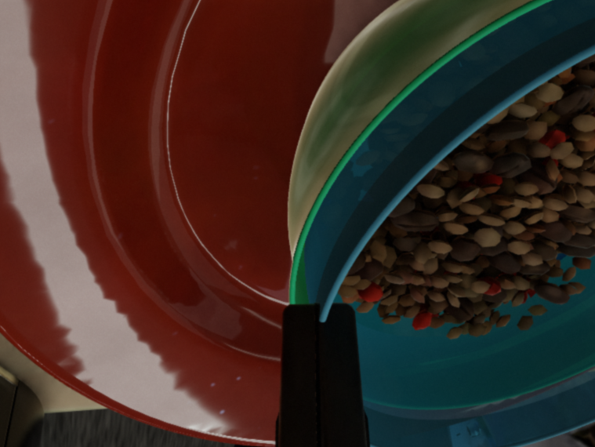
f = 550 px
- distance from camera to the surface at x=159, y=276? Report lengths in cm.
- ~15 cm
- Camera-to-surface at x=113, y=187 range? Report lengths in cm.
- ~13 cm
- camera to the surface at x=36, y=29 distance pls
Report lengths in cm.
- ~10 cm
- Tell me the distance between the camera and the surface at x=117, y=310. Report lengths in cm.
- ~15 cm
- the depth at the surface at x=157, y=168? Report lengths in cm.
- ~14 cm
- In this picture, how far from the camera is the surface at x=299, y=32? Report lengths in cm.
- ~13 cm
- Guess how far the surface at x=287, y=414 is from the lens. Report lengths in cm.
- ~8 cm
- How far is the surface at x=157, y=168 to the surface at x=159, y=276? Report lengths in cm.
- ~3 cm
